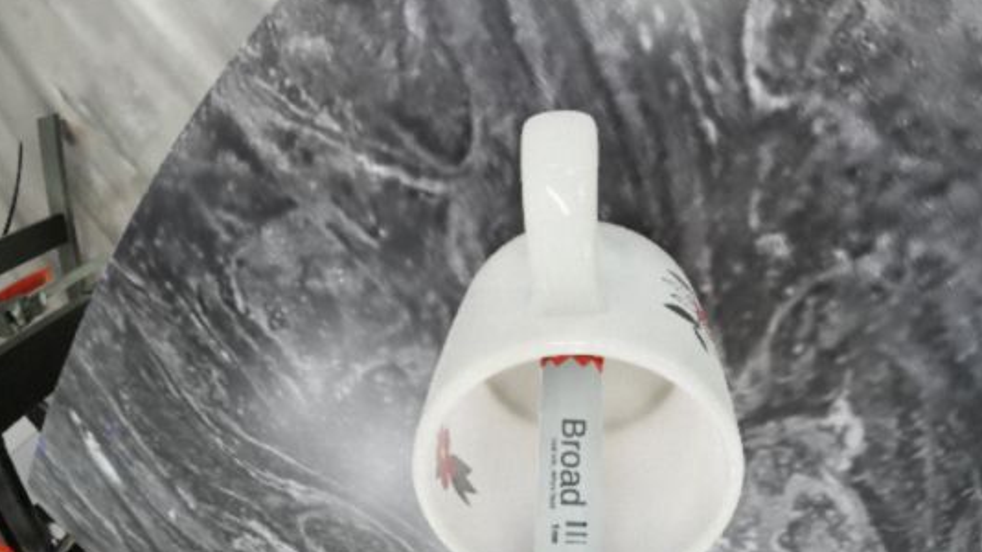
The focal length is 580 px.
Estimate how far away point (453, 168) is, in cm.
21.7
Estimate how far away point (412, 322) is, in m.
0.243
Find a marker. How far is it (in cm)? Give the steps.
Position in the image: (567, 407)
Edges: (537, 495), (601, 496)
Apparent size = √((601 - 537)² + (496 - 495)²) = 64 px
True size ≈ 1.9 cm
Depth = focal length × true size / apparent size = 580 × 1.9 / 64 = 17.2 cm
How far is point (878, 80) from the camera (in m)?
0.197
